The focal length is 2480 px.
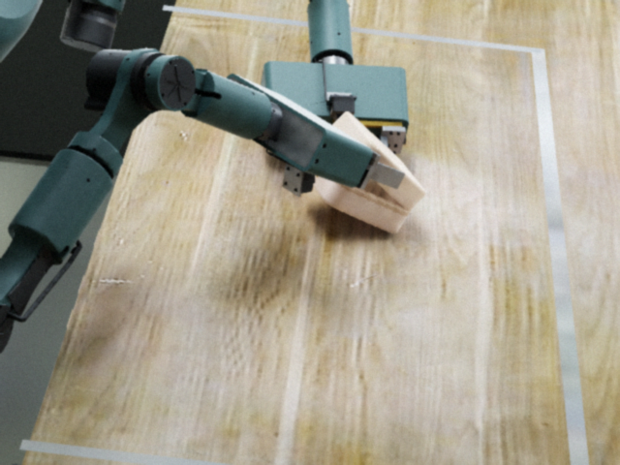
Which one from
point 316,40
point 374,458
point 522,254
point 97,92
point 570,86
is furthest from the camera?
point 570,86

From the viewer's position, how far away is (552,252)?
2529 millimetres

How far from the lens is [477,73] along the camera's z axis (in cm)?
294.4

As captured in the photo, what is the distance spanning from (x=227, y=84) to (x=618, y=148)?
636mm

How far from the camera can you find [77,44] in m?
2.89

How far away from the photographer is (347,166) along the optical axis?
7.756 ft

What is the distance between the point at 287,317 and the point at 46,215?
275mm

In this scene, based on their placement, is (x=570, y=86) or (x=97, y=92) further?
(x=570, y=86)

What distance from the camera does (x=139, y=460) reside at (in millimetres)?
2097

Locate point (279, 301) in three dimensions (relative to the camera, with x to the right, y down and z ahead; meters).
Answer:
(-0.029, 0.066, 2.378)

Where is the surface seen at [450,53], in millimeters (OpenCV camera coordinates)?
(170, -215, 2991)

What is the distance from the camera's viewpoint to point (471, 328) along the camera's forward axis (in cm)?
236.5

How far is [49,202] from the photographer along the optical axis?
2211 millimetres

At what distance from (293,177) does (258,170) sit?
0.21m

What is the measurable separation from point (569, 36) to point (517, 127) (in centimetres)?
31.0

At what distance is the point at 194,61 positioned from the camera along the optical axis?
2895 mm

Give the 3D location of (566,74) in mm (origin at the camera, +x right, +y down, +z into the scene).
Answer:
(306, -189, 2967)

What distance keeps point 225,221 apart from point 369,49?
524 mm

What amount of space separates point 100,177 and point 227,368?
0.681 ft

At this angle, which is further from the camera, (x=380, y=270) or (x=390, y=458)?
(x=380, y=270)

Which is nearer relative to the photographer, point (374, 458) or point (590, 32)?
point (374, 458)

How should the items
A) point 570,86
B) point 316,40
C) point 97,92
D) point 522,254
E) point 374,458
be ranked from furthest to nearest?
point 570,86 → point 316,40 → point 522,254 → point 97,92 → point 374,458

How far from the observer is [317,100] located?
2.64m
